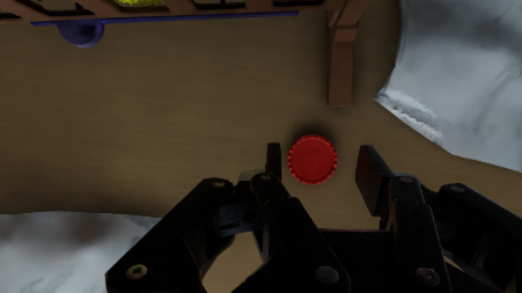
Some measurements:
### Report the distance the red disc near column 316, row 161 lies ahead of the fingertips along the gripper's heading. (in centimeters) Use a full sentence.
To be level with the red disc near column 316, row 161, the gripper must still advance 2.9 centimetres.

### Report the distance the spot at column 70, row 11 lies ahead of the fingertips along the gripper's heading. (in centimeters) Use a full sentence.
To be level with the spot at column 70, row 11, the gripper must still advance 1.2 centimetres.

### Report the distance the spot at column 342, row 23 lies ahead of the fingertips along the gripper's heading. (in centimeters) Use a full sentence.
To be level with the spot at column 342, row 23, the gripper must still advance 2.3 centimetres.

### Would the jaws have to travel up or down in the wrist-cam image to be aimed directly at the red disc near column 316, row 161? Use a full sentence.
Aiming the end effector at the red disc near column 316, row 161 requires, in the camera image, a move down.

